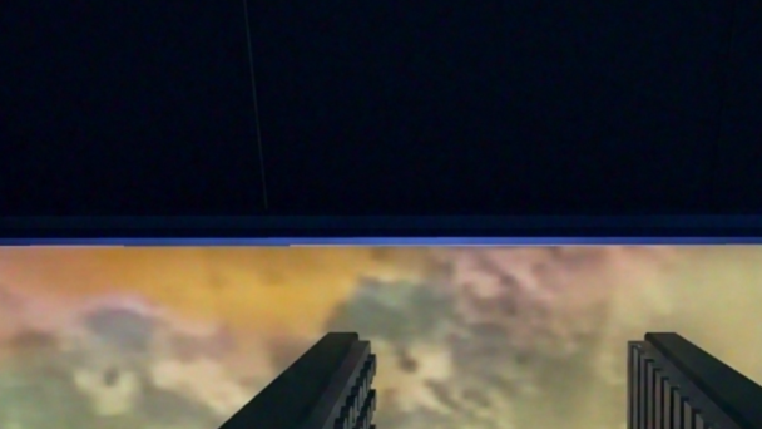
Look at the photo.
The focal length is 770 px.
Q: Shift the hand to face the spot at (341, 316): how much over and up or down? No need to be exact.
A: 3 cm left, then 1 cm up.
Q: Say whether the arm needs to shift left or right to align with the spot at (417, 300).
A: Left.
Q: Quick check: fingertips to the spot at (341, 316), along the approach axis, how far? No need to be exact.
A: 2 cm.
